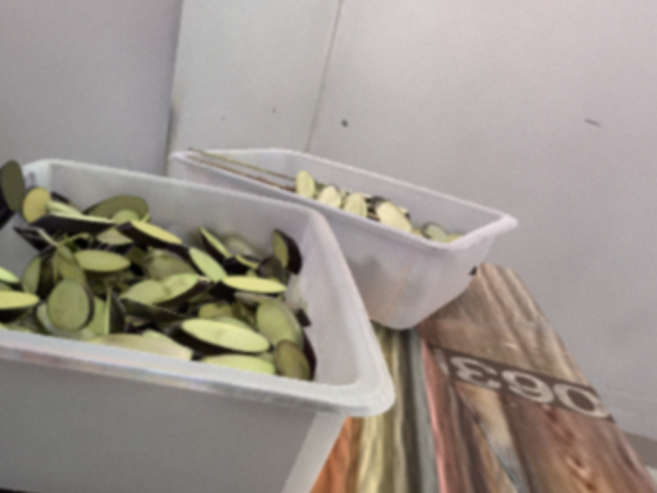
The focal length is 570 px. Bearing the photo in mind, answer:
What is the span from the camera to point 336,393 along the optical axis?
0.21 metres

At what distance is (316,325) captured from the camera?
0.34 m

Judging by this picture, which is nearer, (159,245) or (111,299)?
(111,299)

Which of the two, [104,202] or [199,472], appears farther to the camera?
[104,202]

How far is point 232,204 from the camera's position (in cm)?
48.9

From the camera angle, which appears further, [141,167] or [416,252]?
[141,167]

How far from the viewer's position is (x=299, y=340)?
31.3 centimetres

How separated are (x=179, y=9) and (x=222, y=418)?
64.13 inches

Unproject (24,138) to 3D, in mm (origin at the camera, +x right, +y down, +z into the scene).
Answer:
(-965, -341, 1763)

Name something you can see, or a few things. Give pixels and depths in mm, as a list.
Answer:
- eggplant slice (195,334): 276 mm

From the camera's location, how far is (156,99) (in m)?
1.70

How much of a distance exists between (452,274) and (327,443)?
13.55 inches

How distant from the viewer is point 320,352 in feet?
1.03

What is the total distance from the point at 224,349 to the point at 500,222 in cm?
41.8

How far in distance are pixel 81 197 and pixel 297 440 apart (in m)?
0.33

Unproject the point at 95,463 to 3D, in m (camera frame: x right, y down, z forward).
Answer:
(-0.099, 0.092, 0.226)

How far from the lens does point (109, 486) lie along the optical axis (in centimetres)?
23.2

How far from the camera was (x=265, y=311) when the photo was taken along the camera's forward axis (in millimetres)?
322
